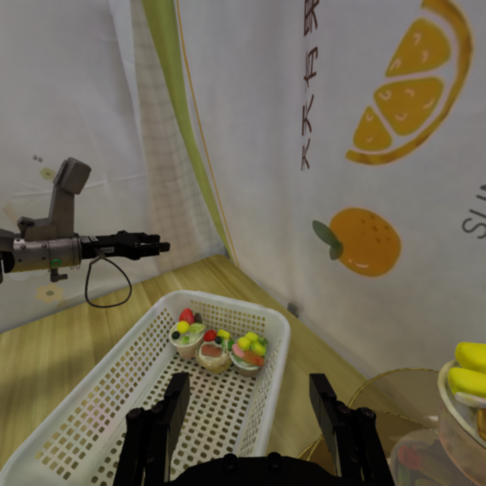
distance from camera to the cupcake at pixel (219,354)?
A) 24 cm
B) 41 cm
Answer: B)
distance from camera to the white plastic basket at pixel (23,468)?
A) 26 cm
B) 78 cm
C) 15 cm
D) 45 cm
Answer: A)
distance from camera to the surface at (264,392)?
A) 9 cm
B) 34 cm
C) 14 cm
D) 22 cm
Answer: B)
distance from camera to the surface at (418,156)?
A) 9 cm
B) 22 cm
C) 14 cm
D) 36 cm
Answer: B)
distance from camera to the surface at (126,347)?
A) 22 cm
B) 69 cm
C) 39 cm
D) 12 cm
Answer: C)
left or right to line up w/ the cupcake at pixel (219,354)?
A) left
B) right
Answer: A)
